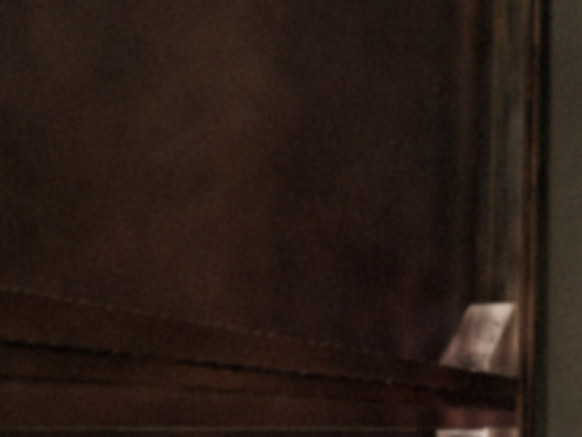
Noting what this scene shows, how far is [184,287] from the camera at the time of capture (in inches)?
6.86

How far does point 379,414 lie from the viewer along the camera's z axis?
0.19 m

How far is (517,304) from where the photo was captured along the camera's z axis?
0.884 ft

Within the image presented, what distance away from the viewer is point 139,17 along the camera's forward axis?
174mm

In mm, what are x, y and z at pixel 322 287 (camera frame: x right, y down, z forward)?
(11, 20, 211)

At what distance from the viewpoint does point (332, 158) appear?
22.1 cm

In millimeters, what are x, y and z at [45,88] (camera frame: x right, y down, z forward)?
(-41, -23, 156)

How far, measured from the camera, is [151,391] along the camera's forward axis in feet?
0.45

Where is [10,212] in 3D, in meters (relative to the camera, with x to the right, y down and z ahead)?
(-0.045, 0.000, 0.147)

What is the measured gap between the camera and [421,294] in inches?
9.98

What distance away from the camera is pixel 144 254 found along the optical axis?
16.7 centimetres

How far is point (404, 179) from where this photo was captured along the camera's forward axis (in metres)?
0.25
